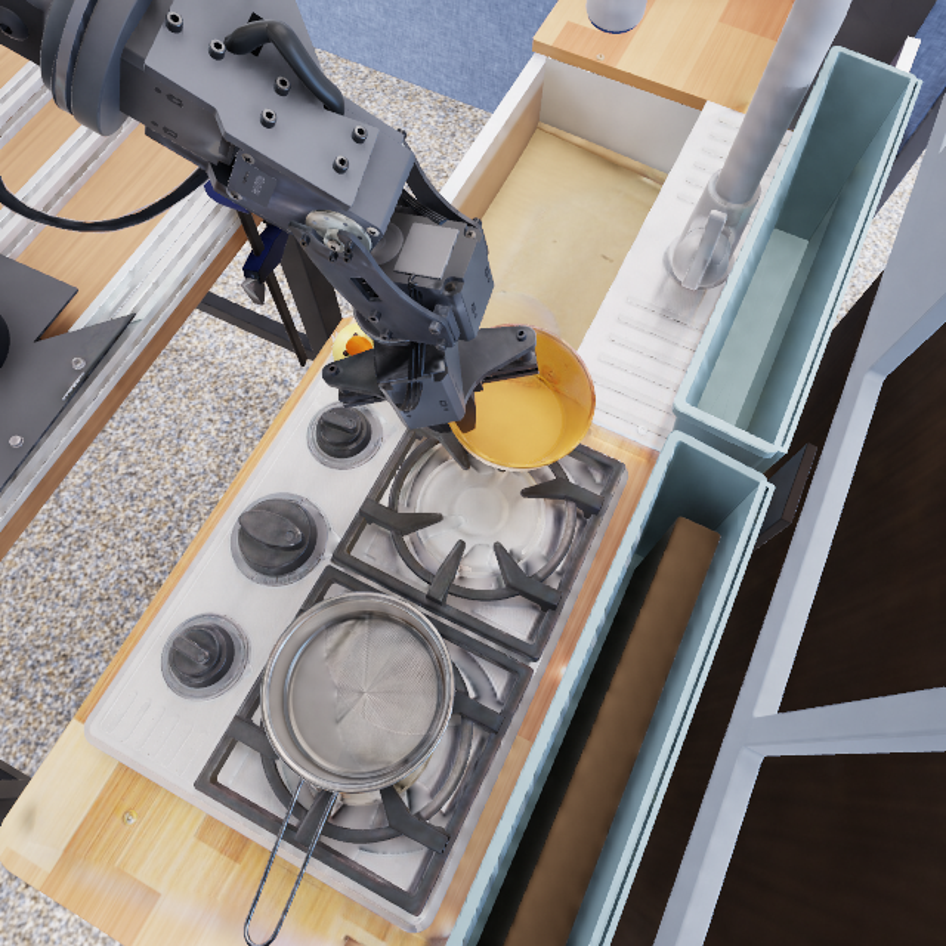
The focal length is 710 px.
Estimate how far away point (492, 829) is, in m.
0.39
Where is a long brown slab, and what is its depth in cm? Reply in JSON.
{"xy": [640, 623], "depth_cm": 29.3}
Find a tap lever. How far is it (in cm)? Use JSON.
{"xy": [704, 247], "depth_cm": 44.2}
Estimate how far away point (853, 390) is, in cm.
23.3
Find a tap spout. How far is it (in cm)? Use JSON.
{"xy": [804, 43], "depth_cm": 35.7}
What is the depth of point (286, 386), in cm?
109.2
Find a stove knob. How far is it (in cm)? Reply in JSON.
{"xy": [213, 657], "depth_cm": 39.5}
